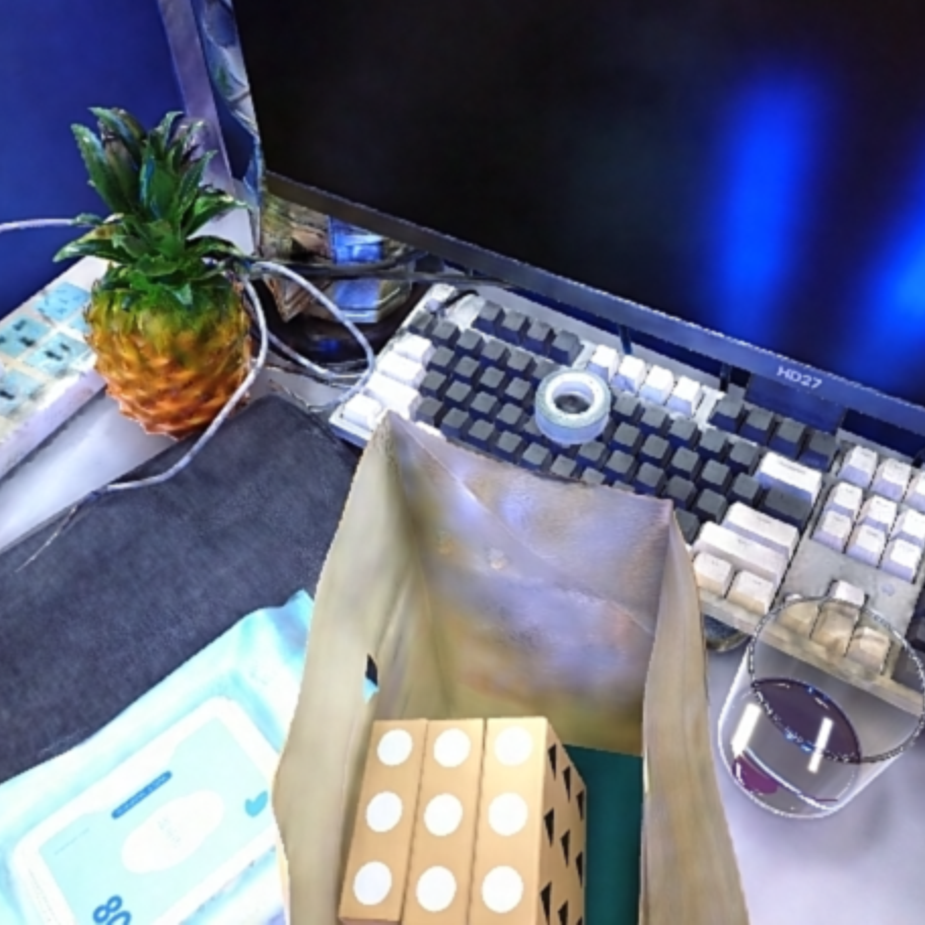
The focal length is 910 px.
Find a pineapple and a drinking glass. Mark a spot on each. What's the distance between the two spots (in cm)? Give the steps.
Pineapple: at (140, 329), depth ≈ 53.2 cm
Drinking glass: at (824, 739), depth ≈ 47.4 cm
Offset in the image plane ≈ 43.3 cm
Depth offset = 53.2 − 47.4 = 5.8 cm
Straight-line distance = √(offset in the image plane² + depth offset²) = √(43.3² + 5.8²) = 43.7 cm
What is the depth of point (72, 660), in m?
0.48
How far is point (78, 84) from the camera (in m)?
0.65
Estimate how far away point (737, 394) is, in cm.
64.4
